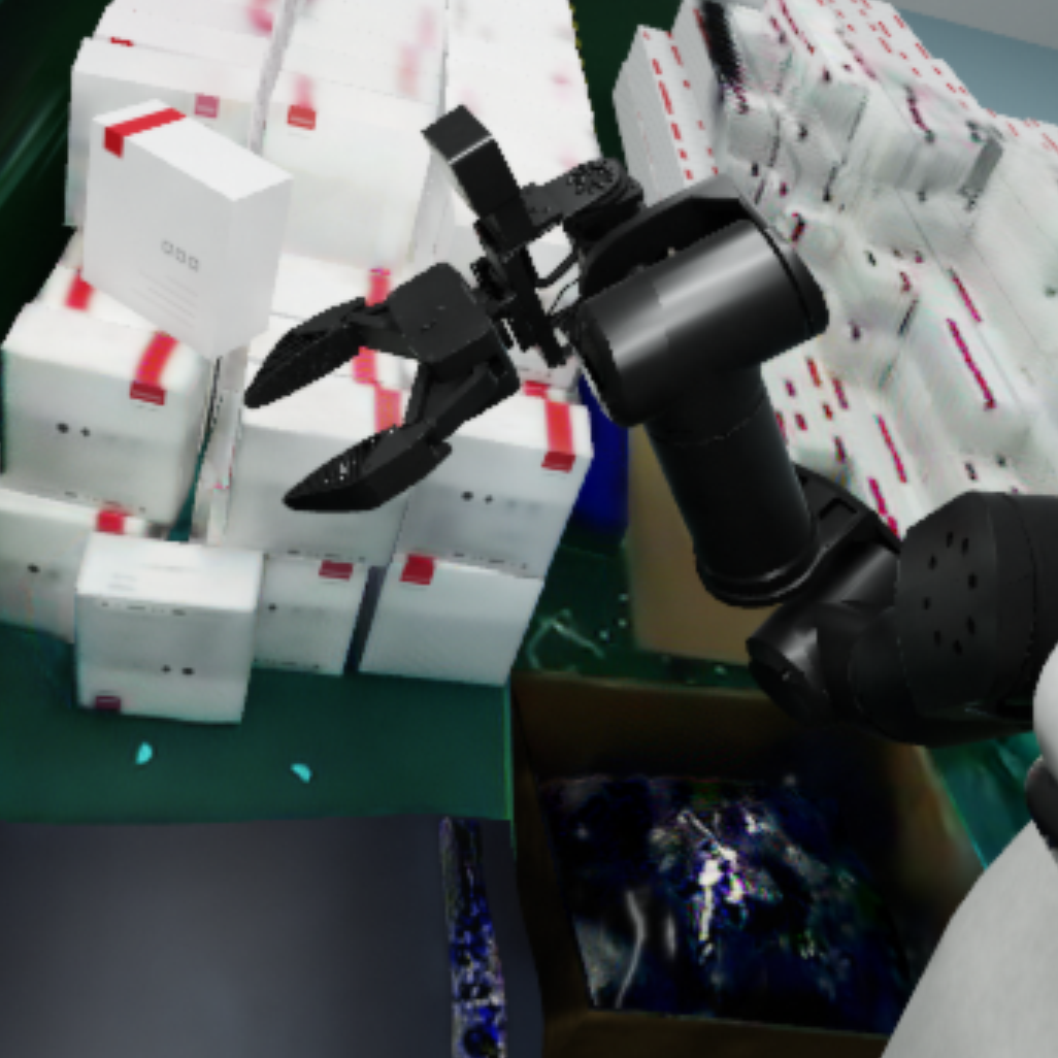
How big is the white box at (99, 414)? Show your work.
Real size ≈ 14.2 cm
Endpoints: (0, 392), (200, 438)
Size in pixels = √((200 − 0)² + (438 − 392)²) = 205 px
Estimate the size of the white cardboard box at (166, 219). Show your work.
Real size ≈ 14.8 cm
Endpoints: (89, 176), (274, 280)
Size in pixels = √((274 − 89)² + (280 − 176)²) = 212 px
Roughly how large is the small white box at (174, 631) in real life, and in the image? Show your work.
Real size ≈ 12.9 cm
Endpoints: (74, 619), (256, 642)
Size in pixels = √((256 − 74)² + (642 − 619)²) = 183 px
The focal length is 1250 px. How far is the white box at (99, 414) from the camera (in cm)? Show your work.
Depth = focal length × real size ÷ size in pixels = 1250 × 14.2 ÷ 205 = 86.6 cm
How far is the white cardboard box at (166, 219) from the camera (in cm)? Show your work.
Depth = focal length × real size ÷ size in pixels = 1250 × 14.8 ÷ 212 = 87.3 cm
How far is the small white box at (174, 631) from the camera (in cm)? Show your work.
Depth = focal length × real size ÷ size in pixels = 1250 × 12.9 ÷ 183 = 88.1 cm
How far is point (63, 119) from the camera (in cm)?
169.1
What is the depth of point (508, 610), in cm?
102.1
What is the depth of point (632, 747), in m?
1.484
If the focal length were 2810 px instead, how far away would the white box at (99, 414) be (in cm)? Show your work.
Depth = focal length × real size ÷ size in pixels = 2810 × 14.2 ÷ 205 = 194.6 cm
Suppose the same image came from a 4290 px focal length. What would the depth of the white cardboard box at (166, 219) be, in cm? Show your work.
Depth = focal length × real size ÷ size in pixels = 4290 × 14.8 ÷ 212 = 299.5 cm
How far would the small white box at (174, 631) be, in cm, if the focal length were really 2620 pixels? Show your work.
Depth = focal length × real size ÷ size in pixels = 2620 × 12.9 ÷ 183 = 184.7 cm
